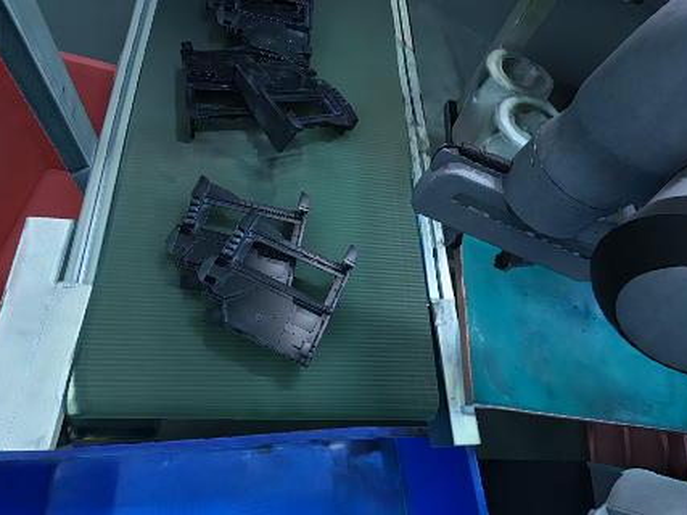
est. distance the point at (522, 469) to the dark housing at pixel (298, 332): 47.0 centimetres
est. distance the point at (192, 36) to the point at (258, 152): 30.1 centimetres
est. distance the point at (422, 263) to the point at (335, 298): 20.9 centimetres
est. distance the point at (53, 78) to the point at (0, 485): 65.4 centimetres
